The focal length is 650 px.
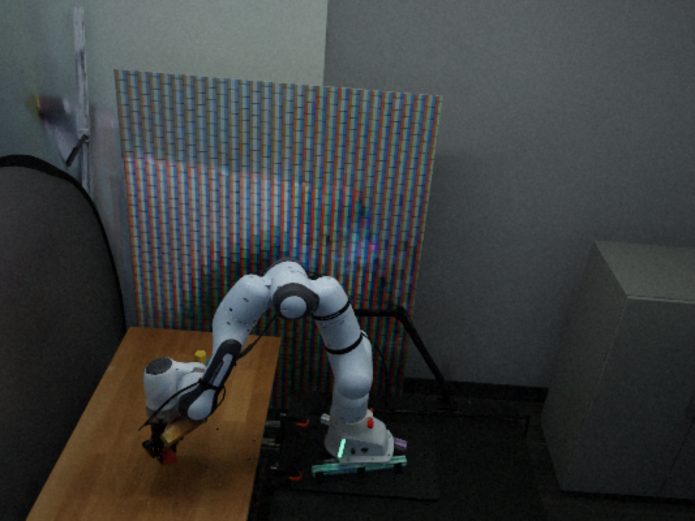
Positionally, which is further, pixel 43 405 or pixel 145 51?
pixel 145 51

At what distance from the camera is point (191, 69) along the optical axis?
2.614 meters

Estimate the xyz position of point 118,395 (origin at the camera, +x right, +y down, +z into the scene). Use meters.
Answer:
(-0.794, 0.468, 2.268)

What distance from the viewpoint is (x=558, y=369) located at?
3.052 metres

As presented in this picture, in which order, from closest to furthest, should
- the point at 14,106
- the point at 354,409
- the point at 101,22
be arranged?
the point at 354,409 → the point at 101,22 → the point at 14,106

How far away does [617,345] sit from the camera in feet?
8.106

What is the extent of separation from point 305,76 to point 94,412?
148.4cm

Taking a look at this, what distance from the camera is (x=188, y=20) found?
251.8cm

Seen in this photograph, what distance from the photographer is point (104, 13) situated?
8.260ft

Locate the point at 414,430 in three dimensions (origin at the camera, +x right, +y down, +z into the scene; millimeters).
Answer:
(228, 581, 2195)

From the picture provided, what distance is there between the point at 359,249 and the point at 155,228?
2.706 ft

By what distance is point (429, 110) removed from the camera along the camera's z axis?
2.394 metres

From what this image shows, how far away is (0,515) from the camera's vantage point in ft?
6.797

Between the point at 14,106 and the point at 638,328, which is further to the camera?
the point at 14,106

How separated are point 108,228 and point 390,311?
1.452 meters

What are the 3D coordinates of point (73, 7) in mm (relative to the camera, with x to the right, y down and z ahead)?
(-1021, -947, 2452)

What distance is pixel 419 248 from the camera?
8.712 ft

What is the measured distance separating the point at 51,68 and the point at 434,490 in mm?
2174

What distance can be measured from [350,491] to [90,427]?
87.4 centimetres

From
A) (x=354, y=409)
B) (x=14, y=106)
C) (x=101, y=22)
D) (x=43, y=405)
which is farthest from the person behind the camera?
(x=14, y=106)

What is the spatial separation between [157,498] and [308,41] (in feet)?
5.673

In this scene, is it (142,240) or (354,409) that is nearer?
(354,409)

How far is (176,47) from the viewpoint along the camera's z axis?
257.2 centimetres
